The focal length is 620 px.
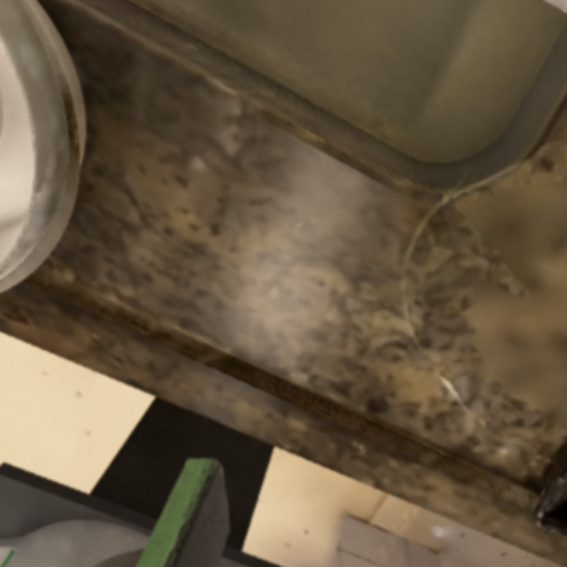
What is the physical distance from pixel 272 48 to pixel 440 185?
13.7cm

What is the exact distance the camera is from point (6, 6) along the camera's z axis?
27.4 centimetres

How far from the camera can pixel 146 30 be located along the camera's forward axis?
1.230ft

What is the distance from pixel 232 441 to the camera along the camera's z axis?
645mm

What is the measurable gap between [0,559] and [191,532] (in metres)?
0.422

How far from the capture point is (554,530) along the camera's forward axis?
370 millimetres

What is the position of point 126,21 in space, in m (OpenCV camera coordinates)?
(-0.080, -0.137, 0.371)

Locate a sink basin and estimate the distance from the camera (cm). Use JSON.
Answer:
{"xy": [118, 9], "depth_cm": 38.6}

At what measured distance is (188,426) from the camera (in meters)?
0.643

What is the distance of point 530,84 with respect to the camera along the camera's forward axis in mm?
385

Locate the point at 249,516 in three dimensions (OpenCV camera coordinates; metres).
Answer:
(-0.030, 0.218, 0.559)

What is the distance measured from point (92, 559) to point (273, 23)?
1.211 ft

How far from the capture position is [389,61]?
39.8 cm

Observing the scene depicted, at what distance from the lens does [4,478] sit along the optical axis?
0.450 meters
